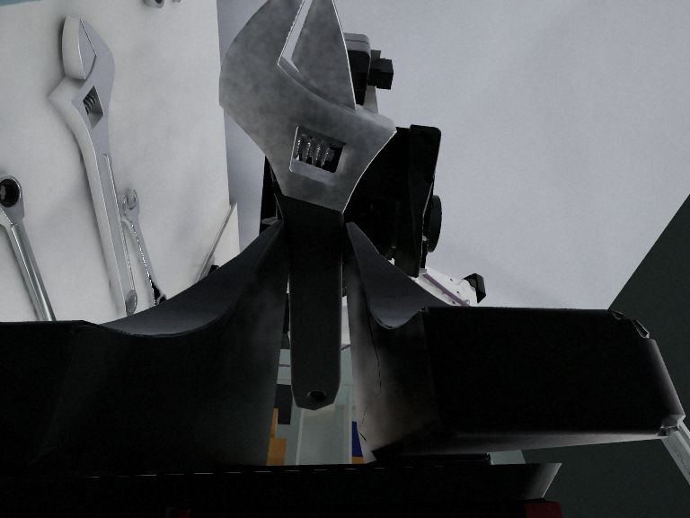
Taking depth into account, the surface at x=533, y=63 and the small silver ratchet ring wrench seen at x=13, y=218 are 73 cm apart.
The surface at x=395, y=45 lies at roughly 65 cm from the camera.
From where the picture was taken, the surface at x=533, y=63 is about 67 cm away.
